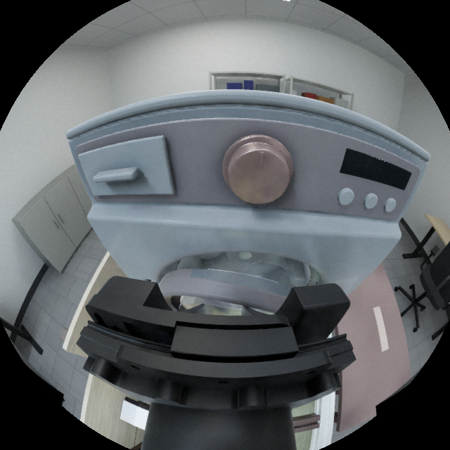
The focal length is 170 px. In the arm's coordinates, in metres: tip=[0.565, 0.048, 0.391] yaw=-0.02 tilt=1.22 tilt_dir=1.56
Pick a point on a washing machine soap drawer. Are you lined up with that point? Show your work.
Washing machine soap drawer: pixel (120, 171)
Going straight down, the gripper lands at: (226, 344)
Offset right in the image ~ -0.082 m
Offset up in the image ~ 0.054 m
Image right, in the arm's axes = (cos(yaw), sin(yaw)) = (cos(-0.02), sin(-0.02)) = (1.000, -0.020)
Image up, in the arm's axes = (-sin(yaw), cos(yaw)) = (0.020, 1.000)
Move = offset right * image right + offset up * image up = -0.082 * (1.000, -0.020) + 0.054 * (0.020, 1.000) = (-0.081, 0.056) m
Goal = tip + move = (0.565, 0.048) + (-0.081, 0.056) = (0.484, 0.104) m
Distance to move = sqrt((-0.081)**2 + 0.056**2) = 0.098 m
Lined up (within 0.02 m)? 0.098 >= 0.02, so no
